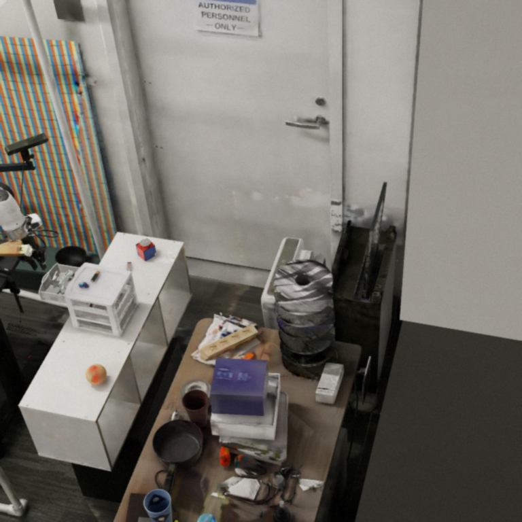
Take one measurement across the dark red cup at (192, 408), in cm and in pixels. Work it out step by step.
True size ≈ 7.8 cm
Edges: (184, 408), (207, 409)
Apparent size = sqrt((207 - 184)^2 + (409 - 408)^2) = 23 px
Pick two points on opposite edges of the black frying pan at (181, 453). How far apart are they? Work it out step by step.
True size ≈ 16.1 cm
Edges: (153, 435), (189, 465)
Apparent size = sqrt((189 - 153)^2 + (465 - 435)^2) = 47 px
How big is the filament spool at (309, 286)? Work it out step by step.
True size ≈ 19.3 cm
Edges: (274, 286), (332, 286)
Apparent size = 332 - 274 = 58 px
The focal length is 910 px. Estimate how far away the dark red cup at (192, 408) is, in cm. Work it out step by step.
Distance from the camera = focal length * true size / apparent size = 910 * 7.8 / 23 = 308.6 cm
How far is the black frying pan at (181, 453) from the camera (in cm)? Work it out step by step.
Distance from the camera = focal length * true size / apparent size = 910 * 16.1 / 47 = 311.7 cm
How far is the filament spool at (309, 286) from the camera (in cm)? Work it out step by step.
Distance from the camera = focal length * true size / apparent size = 910 * 19.3 / 58 = 302.8 cm
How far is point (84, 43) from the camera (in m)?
3.839
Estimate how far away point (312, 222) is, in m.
4.367
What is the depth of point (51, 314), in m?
4.645
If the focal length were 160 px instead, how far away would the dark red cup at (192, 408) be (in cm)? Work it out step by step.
Distance from the camera = focal length * true size / apparent size = 160 * 7.8 / 23 = 54.3 cm
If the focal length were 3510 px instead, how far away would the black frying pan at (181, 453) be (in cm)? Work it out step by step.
Distance from the camera = focal length * true size / apparent size = 3510 * 16.1 / 47 = 1202.4 cm
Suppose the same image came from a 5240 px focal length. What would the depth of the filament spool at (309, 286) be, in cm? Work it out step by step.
Distance from the camera = focal length * true size / apparent size = 5240 * 19.3 / 58 = 1743.7 cm
